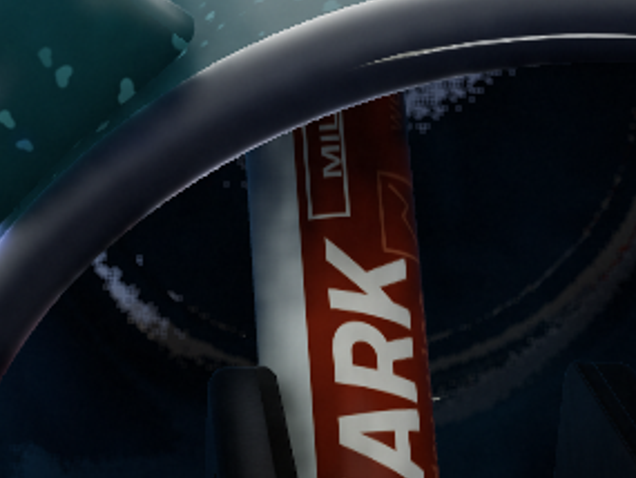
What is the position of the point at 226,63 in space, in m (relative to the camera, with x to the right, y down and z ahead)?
(-0.006, -0.012, 0.118)

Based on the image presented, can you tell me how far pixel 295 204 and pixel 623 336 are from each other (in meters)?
0.070

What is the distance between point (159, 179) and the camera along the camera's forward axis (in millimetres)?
115

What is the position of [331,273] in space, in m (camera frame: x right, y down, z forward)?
(0.001, 0.003, 0.163)

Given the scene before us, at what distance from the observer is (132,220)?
117mm

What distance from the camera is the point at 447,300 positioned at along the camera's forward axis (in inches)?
8.78

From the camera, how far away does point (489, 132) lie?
212 millimetres

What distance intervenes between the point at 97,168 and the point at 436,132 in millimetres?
98

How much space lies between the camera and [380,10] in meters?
0.116

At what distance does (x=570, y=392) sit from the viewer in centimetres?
16.9

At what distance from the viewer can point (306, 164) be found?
16.7cm

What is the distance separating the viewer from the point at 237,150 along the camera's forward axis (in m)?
0.115

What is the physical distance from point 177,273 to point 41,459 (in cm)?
4.0

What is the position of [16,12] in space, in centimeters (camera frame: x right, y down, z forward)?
(-2.1, -1.6, 12.1)

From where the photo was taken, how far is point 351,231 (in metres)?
0.164

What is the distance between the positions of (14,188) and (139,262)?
84 mm
